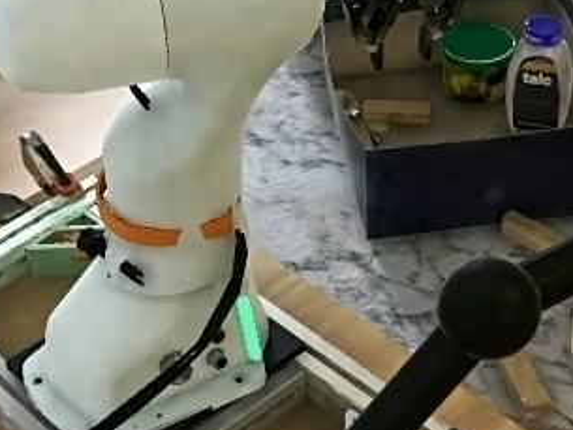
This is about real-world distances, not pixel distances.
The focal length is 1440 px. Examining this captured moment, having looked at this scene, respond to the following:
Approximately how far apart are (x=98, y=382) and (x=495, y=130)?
659 millimetres

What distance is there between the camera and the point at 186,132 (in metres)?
1.095

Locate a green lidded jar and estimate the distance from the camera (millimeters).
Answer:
[481,83], 1670 millimeters

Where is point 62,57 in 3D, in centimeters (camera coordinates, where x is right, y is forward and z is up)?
(-15.9, 102.3, 11.2)

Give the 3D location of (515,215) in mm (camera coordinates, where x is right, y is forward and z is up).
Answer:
(235, 1498, 0)

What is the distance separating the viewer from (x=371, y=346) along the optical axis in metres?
1.321

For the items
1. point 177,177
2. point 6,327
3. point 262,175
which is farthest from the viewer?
point 262,175

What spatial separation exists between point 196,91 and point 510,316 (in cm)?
43.8

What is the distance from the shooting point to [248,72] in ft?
3.505

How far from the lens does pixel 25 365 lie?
4.094 ft

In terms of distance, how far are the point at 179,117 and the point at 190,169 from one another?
0.041 m

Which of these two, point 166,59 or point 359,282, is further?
point 359,282

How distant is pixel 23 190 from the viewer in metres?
2.834

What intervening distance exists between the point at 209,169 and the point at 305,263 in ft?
1.301

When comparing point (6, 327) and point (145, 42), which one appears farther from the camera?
point (6, 327)

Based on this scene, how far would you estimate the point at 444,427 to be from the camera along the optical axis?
1.196 metres

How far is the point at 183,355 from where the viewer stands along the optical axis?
113.4 centimetres

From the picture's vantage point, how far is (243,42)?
3.440ft
